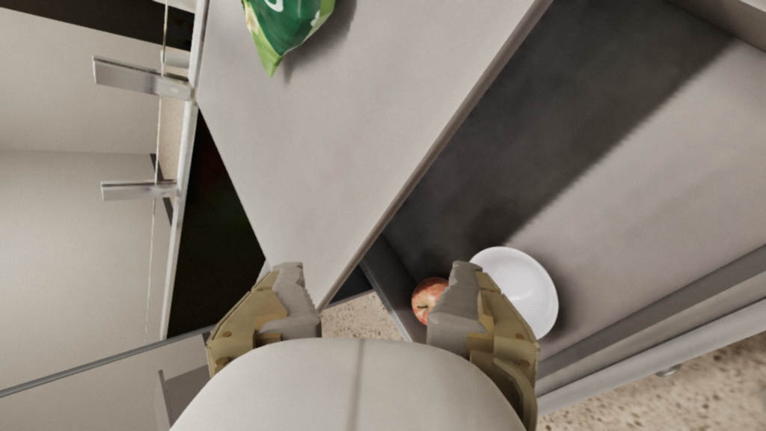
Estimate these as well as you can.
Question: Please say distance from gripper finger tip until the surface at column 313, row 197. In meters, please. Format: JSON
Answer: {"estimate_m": 0.239}

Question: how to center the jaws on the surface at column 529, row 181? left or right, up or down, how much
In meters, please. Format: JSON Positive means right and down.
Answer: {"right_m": 0.203, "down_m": -0.021}

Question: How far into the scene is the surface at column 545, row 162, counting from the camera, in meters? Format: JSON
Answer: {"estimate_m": 0.407}

